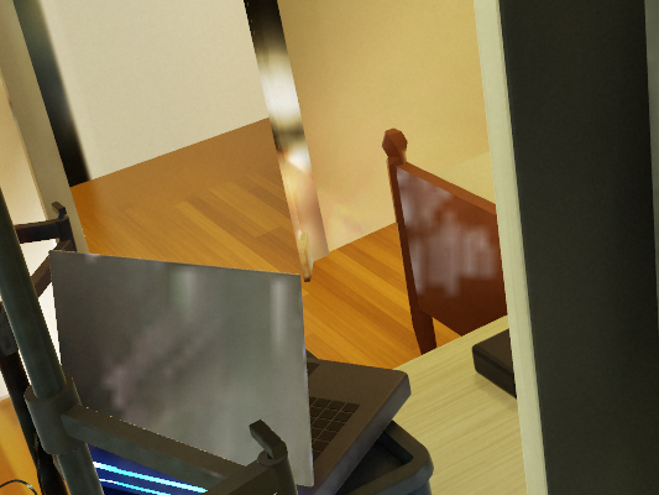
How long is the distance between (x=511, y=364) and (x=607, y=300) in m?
1.071

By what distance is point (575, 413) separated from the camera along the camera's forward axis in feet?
2.417

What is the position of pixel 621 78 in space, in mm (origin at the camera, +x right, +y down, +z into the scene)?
(160, -92, 660)

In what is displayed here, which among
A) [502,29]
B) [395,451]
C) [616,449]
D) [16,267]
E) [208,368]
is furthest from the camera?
[395,451]

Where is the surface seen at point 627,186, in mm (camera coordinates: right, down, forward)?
(171, -35, 690)

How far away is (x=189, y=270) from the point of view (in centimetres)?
130.7

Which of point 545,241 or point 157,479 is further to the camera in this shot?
point 157,479

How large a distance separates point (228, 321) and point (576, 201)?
0.676 meters

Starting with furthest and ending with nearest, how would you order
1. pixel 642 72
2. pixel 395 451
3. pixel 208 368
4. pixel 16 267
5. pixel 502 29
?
pixel 395 451 → pixel 208 368 → pixel 16 267 → pixel 642 72 → pixel 502 29

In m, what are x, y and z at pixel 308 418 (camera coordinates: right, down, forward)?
(-0.022, 0.181, 1.273)

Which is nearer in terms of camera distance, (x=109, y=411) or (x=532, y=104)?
(x=532, y=104)

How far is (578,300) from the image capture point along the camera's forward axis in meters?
0.704

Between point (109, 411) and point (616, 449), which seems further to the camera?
point (109, 411)

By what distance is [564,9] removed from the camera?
24.62 inches

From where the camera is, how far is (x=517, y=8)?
2.006 feet

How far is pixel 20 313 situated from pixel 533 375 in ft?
1.416

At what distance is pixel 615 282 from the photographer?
713mm

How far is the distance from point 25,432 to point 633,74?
1.157 meters

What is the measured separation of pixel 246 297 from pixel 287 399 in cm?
11.6

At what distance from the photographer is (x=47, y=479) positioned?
1.639 metres

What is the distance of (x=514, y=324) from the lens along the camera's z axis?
2.331 feet

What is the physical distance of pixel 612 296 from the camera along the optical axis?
2.348 feet

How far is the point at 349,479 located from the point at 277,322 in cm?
24.1
